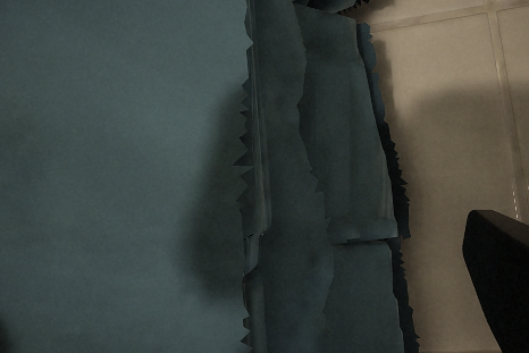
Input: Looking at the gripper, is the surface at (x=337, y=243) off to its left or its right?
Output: Right.
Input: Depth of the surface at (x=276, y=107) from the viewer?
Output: 101 millimeters.
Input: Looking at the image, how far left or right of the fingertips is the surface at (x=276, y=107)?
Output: Right: 6 millimeters.
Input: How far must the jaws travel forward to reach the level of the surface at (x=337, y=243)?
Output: 30 millimeters.
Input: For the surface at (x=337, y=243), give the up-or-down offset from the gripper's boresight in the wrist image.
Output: Down: 21 millimeters.
